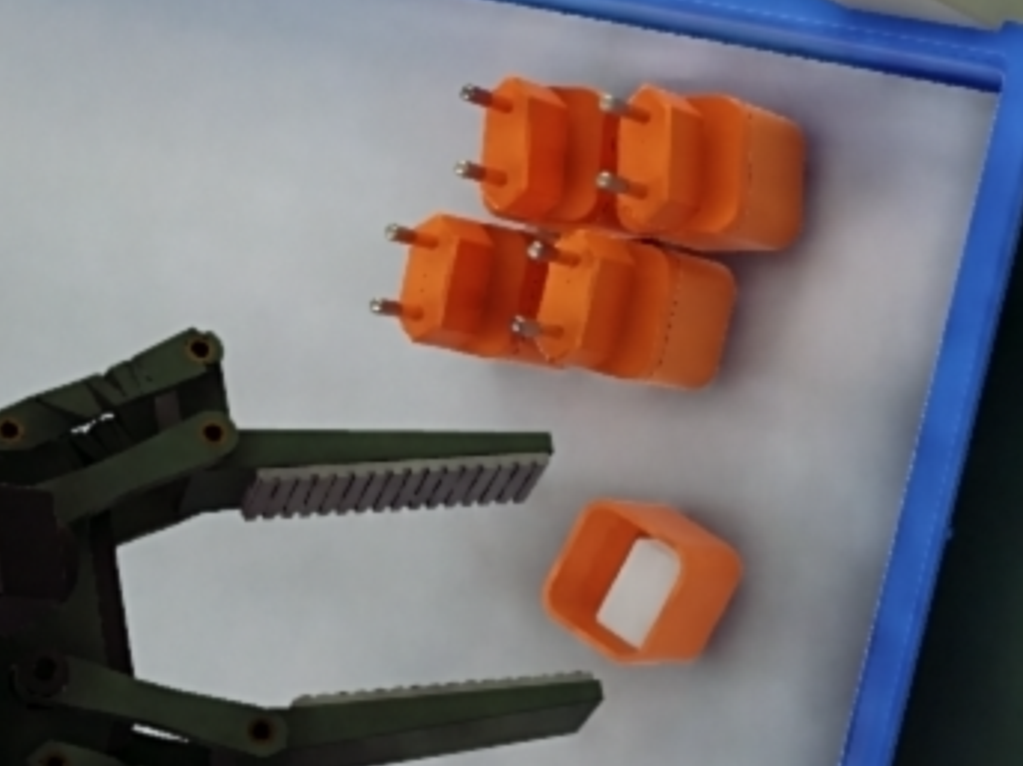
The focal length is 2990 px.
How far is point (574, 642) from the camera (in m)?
0.769
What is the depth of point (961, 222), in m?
0.722
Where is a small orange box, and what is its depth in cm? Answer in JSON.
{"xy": [675, 585], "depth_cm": 71.9}
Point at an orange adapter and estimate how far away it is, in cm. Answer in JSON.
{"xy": [684, 156], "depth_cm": 70.1}
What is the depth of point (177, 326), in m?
0.826
